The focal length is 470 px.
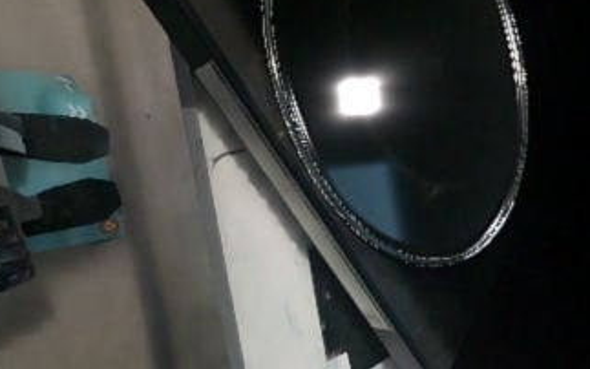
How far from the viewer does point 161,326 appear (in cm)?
108.2

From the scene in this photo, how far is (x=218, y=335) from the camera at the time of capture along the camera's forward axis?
116.0 cm

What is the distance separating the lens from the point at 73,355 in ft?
3.20

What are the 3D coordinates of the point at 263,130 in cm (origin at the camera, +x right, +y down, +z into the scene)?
(-1.8, -3.3, 31.2)

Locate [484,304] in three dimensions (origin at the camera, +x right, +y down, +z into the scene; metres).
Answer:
(0.192, 0.122, 0.444)

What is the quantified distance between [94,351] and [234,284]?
789 millimetres

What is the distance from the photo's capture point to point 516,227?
0.50 meters

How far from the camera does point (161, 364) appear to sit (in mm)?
1072

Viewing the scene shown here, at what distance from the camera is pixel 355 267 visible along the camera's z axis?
0.35 meters

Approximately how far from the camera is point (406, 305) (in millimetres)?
377

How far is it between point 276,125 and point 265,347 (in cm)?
17.5

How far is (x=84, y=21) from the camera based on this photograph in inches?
41.72

